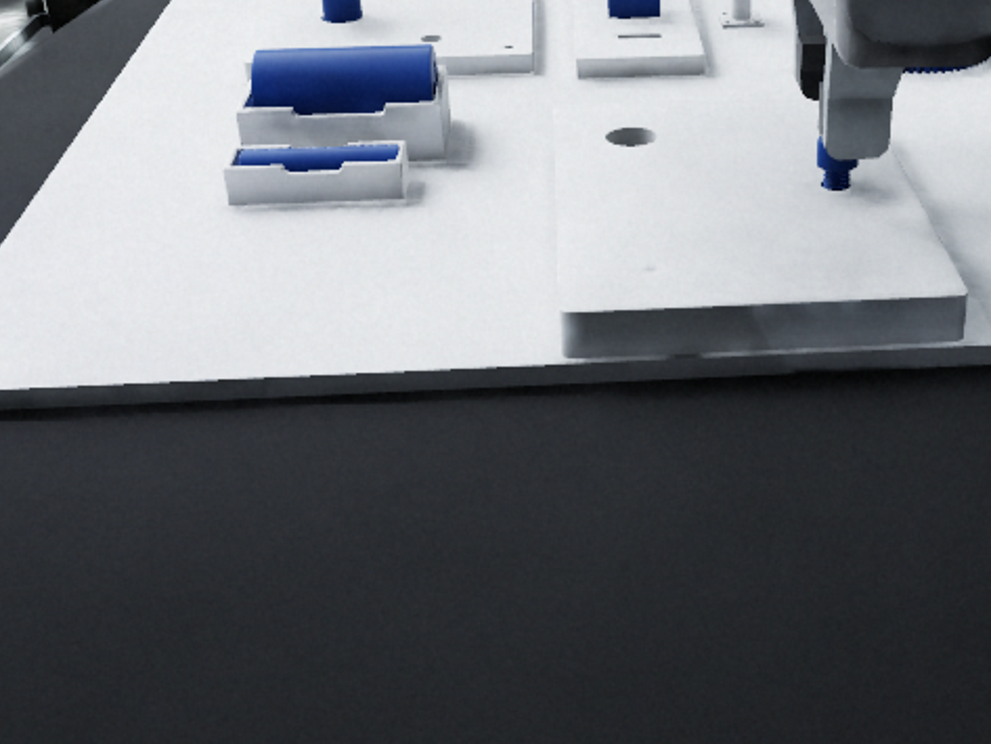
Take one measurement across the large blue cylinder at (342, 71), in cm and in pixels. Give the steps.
Actual span ≈ 2.3 cm
Endpoints: (342, 46), (344, 113)
Span in the image = √((344 − 342)² + (113 − 46)²) = 67 px
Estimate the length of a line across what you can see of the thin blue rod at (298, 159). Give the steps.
Actual span ≈ 4.9 cm
Endpoints: (239, 162), (397, 156)
Span in the image = √((397 − 239)² + (162 − 156)²) = 158 px
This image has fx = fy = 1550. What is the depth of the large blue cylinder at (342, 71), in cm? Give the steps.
Depth = focal length × actual span ÷ span in the image = 1550 × 2.3 ÷ 67 = 53.2 cm
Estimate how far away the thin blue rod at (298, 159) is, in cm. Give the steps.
Depth = focal length × actual span ÷ span in the image = 1550 × 4.9 ÷ 158 = 48.1 cm
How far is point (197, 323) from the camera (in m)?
0.42
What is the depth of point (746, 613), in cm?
32.1
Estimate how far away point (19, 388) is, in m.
0.39
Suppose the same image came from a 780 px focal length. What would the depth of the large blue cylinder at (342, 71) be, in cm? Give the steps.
Depth = focal length × actual span ÷ span in the image = 780 × 2.3 ÷ 67 = 26.8 cm
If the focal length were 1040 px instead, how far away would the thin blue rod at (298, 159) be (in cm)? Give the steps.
Depth = focal length × actual span ÷ span in the image = 1040 × 4.9 ÷ 158 = 32.3 cm
